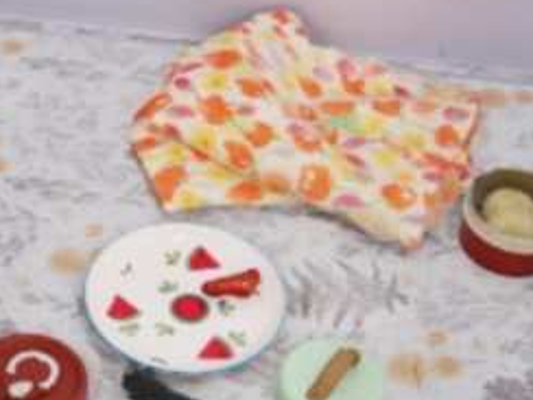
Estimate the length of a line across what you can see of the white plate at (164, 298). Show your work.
Real span ~ 20.5 cm
Edges: (83, 299), (285, 299)
Span in pixels = 285 - 83 = 202 px
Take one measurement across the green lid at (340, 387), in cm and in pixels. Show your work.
Real span ~ 11.0 cm
Edges: (273, 387), (386, 387)
Span in pixels = 386 - 273 = 113 px
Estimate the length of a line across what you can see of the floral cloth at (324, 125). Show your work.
Real span ~ 36.6 cm
Edges: (148, 99), (469, 148)
Span in pixels = sqrt((469 - 148)**2 + (148 - 99)**2) = 325 px
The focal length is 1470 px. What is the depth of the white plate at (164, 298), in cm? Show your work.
Distance = focal length * real span / span in pixels = 1470 * 20.5 / 202 = 149.2 cm
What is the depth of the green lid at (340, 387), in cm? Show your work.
Distance = focal length * real span / span in pixels = 1470 * 11.0 / 113 = 143.1 cm
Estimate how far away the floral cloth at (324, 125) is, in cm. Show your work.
Distance = focal length * real span / span in pixels = 1470 * 36.6 / 325 = 165.5 cm
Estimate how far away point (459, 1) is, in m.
1.741
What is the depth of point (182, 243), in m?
1.543
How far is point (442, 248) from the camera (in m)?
1.594
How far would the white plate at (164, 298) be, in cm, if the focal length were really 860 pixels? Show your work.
Distance = focal length * real span / span in pixels = 860 * 20.5 / 202 = 87.3 cm
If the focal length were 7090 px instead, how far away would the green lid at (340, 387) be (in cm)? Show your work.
Distance = focal length * real span / span in pixels = 7090 * 11.0 / 113 = 690.2 cm
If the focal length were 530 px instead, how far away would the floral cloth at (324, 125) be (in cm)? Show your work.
Distance = focal length * real span / span in pixels = 530 * 36.6 / 325 = 59.7 cm
